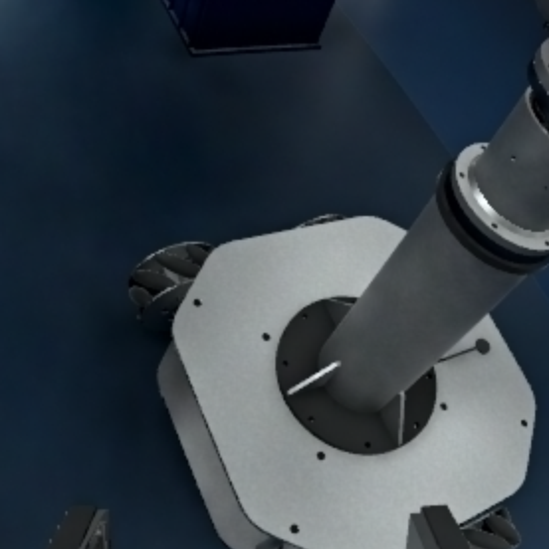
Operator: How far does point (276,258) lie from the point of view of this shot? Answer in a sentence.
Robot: The distance from the camera to point (276,258) is 1.0 meters.
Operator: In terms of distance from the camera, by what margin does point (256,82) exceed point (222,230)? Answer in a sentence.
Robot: Seen from the camera, point (256,82) lies further off than point (222,230) by about 0.3 meters.
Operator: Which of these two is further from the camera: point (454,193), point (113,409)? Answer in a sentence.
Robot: Of point (454,193) and point (113,409), the camera is farther from point (113,409).
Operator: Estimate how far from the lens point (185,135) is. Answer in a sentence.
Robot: In this image, the depth of point (185,135) is roughly 1.5 meters.
